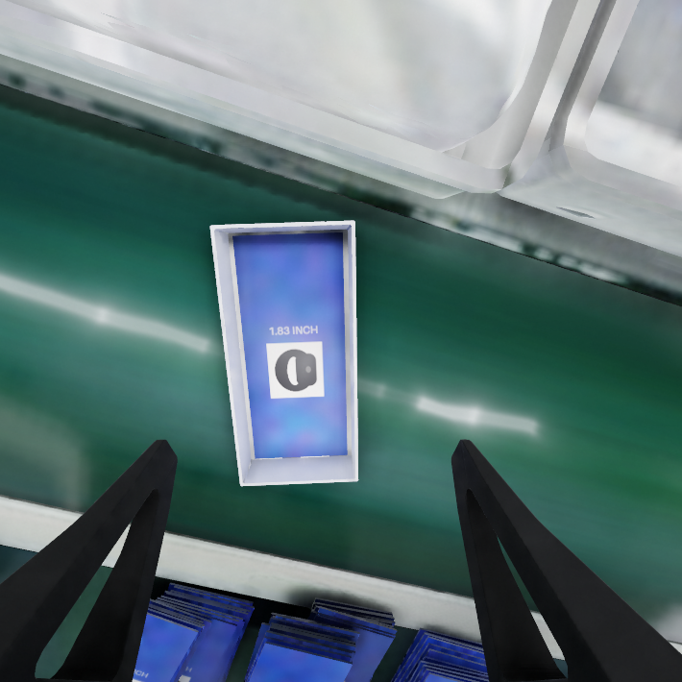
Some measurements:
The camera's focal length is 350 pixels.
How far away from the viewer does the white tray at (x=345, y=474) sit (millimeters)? about 204 mm
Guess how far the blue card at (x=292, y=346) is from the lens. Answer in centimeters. about 20.3 cm
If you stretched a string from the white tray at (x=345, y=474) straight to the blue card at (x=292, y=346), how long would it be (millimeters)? about 83 mm
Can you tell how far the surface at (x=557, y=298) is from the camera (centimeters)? about 21.1 cm
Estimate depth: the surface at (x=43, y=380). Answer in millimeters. about 203 mm
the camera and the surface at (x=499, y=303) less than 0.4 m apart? yes
